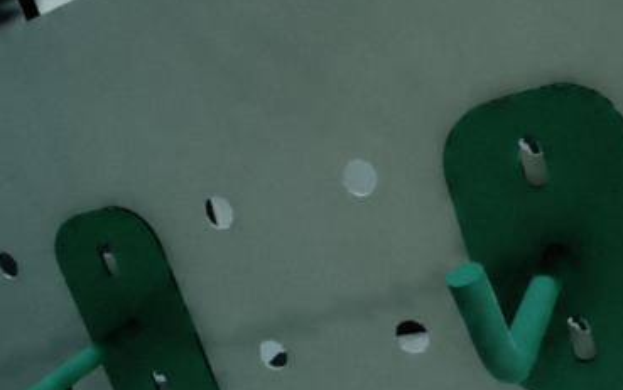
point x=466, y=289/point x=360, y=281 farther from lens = point x=360, y=281
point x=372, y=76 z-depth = 10.5 cm
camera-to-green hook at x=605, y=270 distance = 9.8 cm
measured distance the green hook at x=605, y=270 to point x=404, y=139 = 3.2 cm
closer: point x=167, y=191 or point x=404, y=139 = point x=404, y=139
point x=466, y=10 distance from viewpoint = 9.7 cm
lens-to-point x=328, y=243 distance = 11.6 cm
